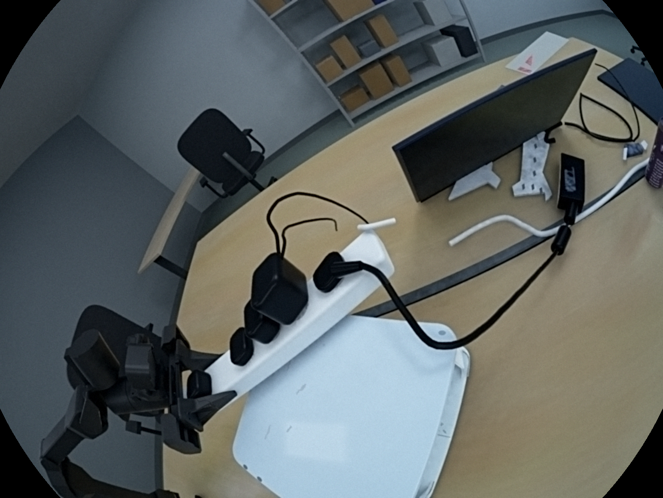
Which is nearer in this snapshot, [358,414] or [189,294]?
[358,414]

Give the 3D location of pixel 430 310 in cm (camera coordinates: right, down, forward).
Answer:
(15.7, 9.8, 37.4)

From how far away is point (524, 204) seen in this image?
0.352 m

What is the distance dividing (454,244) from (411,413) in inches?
11.97

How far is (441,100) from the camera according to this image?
629 mm

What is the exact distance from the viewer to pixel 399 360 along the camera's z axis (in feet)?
0.716

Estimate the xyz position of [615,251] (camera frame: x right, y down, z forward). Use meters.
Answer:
(0.437, 0.004, 0.212)

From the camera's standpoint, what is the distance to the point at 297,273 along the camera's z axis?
268 millimetres

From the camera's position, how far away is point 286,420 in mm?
246

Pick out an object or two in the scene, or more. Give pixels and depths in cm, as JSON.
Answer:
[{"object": "black power adapter", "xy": [568, 170], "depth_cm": 28.6}, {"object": "flat black plug", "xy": [241, 342], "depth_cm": 26.5}, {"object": "large black charger", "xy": [273, 297], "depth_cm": 23.2}, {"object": "angled black plug", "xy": [323, 277], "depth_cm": 25.7}, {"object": "black screen", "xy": [521, 105], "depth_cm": 24.9}]

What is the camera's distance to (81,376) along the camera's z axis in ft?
0.601

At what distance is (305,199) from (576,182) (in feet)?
2.225

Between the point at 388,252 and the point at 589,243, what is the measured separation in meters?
0.374

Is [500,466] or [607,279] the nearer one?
[500,466]

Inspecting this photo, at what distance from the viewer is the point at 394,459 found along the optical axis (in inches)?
6.52

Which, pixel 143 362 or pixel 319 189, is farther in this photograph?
pixel 319 189

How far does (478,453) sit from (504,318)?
19.5 centimetres

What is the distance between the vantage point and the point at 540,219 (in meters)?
0.323
